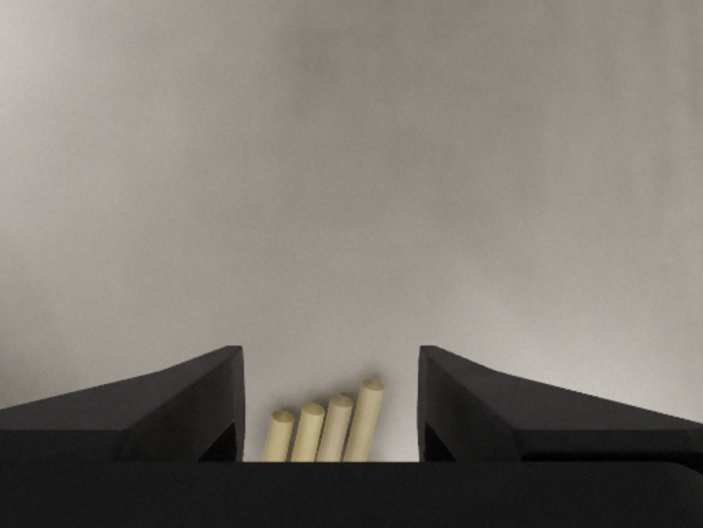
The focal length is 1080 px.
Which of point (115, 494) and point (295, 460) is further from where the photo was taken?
point (295, 460)

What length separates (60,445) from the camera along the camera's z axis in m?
0.093

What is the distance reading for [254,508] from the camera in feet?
0.285

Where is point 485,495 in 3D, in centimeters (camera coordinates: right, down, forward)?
(1.1, 1.9, 8.8)

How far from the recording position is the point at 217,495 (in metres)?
0.088

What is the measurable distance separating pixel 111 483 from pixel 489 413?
3.8 cm

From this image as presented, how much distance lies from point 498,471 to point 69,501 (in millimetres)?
35

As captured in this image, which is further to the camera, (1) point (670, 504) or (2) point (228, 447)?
(2) point (228, 447)

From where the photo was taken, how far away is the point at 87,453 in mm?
91

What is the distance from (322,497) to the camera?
88 millimetres

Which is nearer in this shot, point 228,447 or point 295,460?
point 228,447

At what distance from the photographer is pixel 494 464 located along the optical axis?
0.296 ft

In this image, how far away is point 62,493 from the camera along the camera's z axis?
0.288 ft

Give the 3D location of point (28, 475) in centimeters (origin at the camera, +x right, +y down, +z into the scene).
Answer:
(-2.7, 1.8, 8.9)

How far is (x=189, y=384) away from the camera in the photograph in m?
0.124

